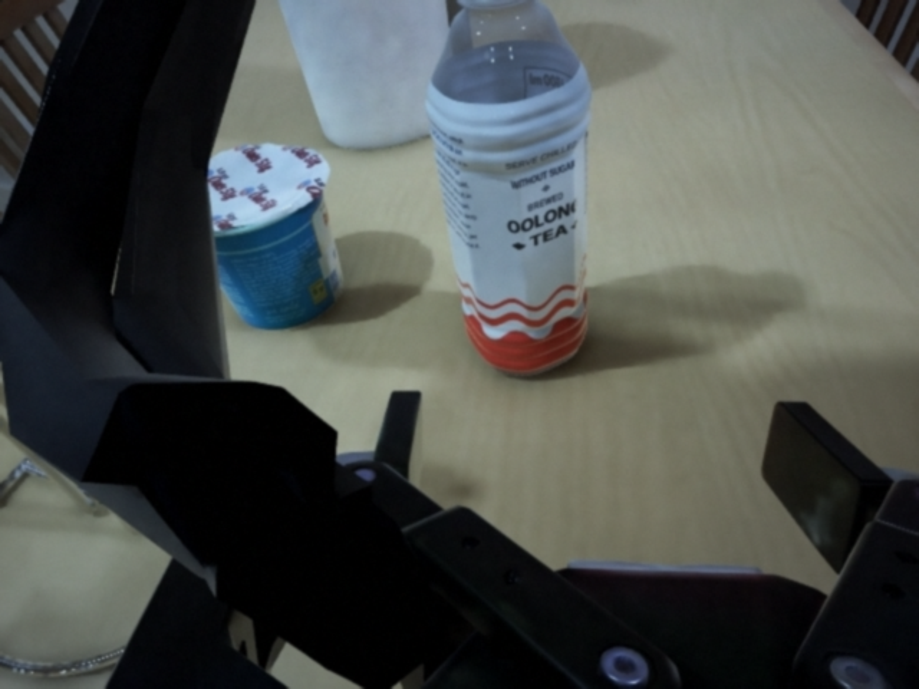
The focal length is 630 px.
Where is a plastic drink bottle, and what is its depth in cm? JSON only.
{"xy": [496, 144], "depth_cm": 24.4}
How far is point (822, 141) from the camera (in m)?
0.47
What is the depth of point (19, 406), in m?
0.02
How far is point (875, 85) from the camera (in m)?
0.52
